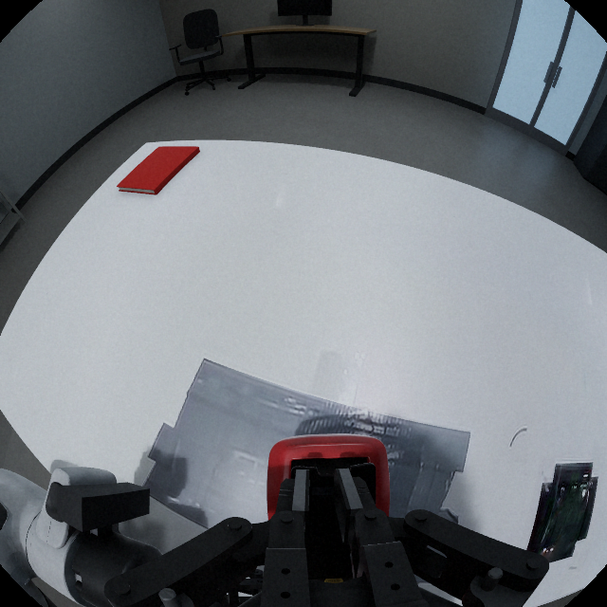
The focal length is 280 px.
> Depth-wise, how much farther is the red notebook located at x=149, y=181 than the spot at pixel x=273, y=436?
Roughly 19.0cm.
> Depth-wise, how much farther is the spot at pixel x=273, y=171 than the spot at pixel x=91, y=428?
Roughly 20.4cm.
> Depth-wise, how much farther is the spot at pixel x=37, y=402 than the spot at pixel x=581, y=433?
Roughly 4.0cm.
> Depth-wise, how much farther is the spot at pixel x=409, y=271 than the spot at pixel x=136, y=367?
Roughly 5.5cm.
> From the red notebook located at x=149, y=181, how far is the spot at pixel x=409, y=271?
Roughly 48.2cm.
